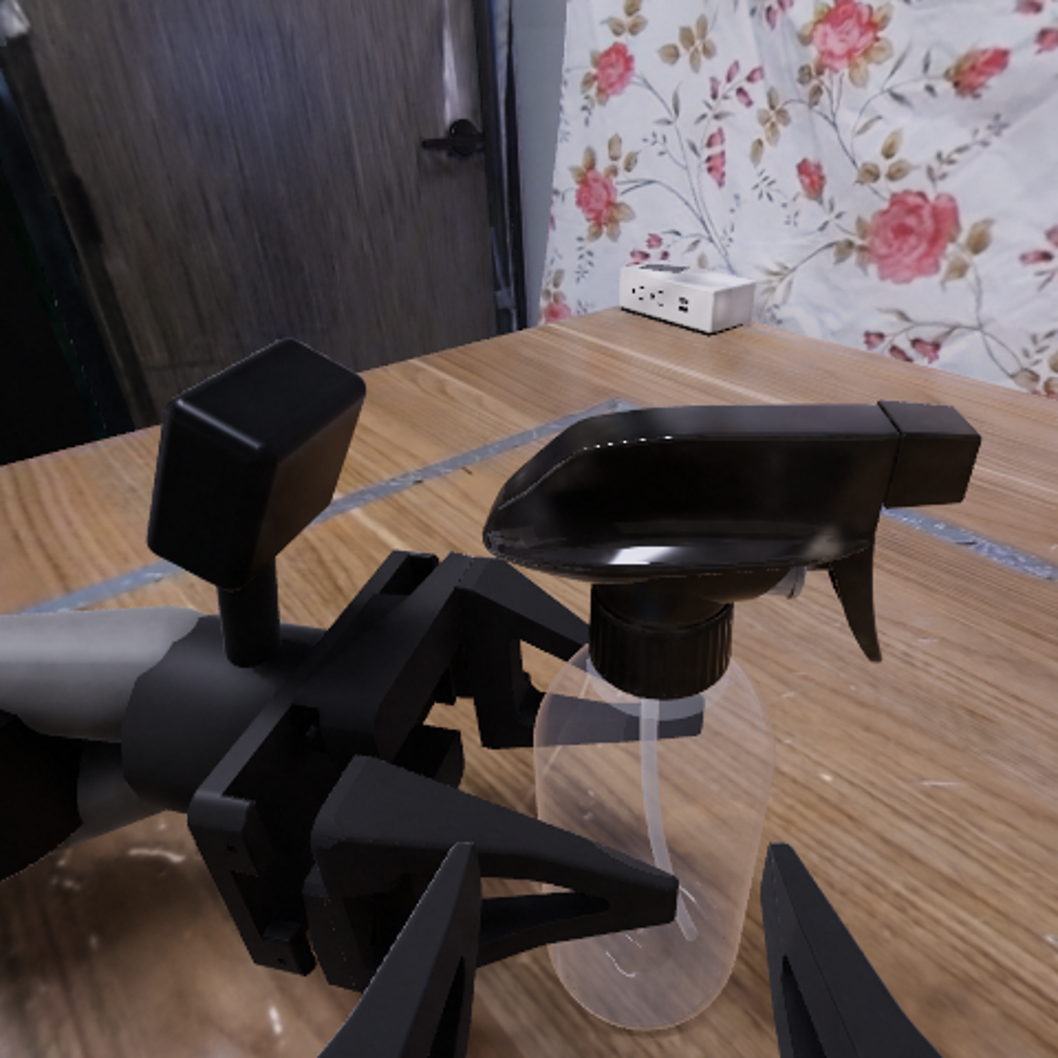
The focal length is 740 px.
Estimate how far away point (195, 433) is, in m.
0.14
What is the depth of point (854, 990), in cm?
8.6
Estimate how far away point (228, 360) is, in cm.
173.5
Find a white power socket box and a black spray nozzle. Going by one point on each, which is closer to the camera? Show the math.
White power socket box: at (715, 296), depth ≈ 75.0 cm
Black spray nozzle: at (671, 594), depth ≈ 14.1 cm
Depths: 14.1 < 75.0
Answer: black spray nozzle
